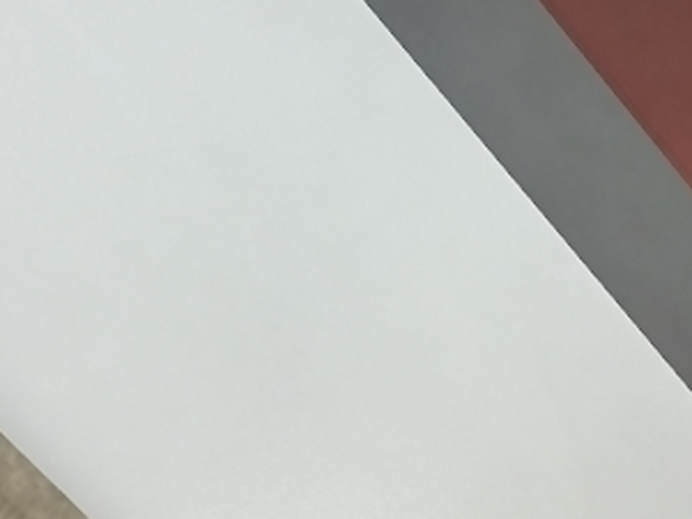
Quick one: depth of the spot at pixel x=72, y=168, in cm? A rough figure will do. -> 37
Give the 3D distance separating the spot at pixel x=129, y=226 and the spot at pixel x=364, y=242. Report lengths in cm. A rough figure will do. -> 8
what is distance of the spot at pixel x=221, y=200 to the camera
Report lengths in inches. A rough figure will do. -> 16
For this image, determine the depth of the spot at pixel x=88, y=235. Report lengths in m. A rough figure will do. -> 0.37
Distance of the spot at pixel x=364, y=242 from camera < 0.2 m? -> No.
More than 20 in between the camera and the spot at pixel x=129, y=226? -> No.
